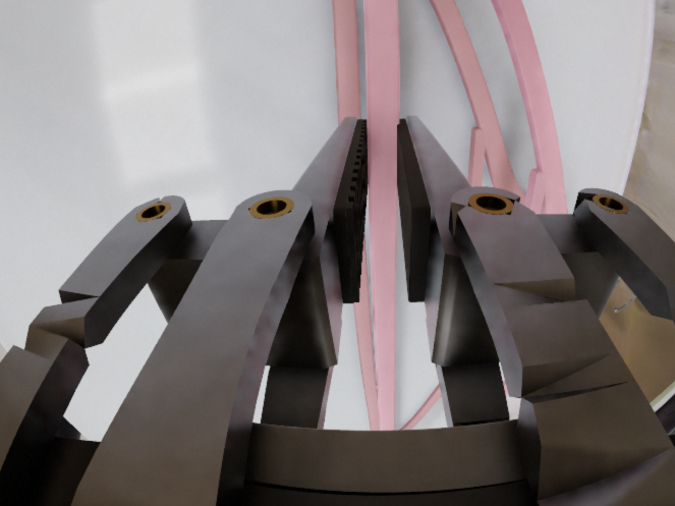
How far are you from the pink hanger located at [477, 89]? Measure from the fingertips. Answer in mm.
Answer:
About 71 millimeters.
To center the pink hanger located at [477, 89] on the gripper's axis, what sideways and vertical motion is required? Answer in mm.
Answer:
Right: 45 millimeters; up: 14 millimeters.
